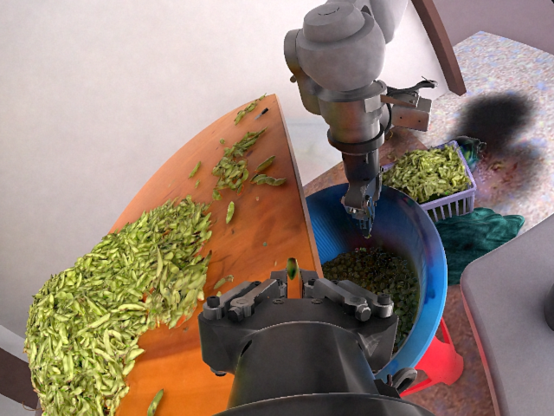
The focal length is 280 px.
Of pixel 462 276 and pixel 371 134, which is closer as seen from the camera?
pixel 371 134

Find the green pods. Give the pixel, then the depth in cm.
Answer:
(233, 170), 48.0 cm

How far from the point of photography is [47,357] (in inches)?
12.56

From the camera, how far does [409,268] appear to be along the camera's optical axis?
1.534 ft

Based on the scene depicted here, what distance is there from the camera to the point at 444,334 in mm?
590

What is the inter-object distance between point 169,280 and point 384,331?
0.332 m

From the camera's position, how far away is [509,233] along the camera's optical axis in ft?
2.368

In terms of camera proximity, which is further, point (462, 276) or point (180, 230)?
point (462, 276)

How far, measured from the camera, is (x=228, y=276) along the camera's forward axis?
31.9cm

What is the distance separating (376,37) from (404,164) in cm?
83.7

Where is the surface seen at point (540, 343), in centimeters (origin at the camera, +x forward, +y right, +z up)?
(34.2, 56.6, -29.1)

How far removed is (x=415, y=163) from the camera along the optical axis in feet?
2.929

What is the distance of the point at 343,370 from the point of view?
61mm

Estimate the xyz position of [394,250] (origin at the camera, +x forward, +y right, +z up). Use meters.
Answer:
(0.508, 0.233, -0.085)

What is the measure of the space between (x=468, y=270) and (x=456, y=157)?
504 millimetres

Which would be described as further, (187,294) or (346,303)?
(187,294)

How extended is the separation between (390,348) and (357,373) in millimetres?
60

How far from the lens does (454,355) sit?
55.7 cm
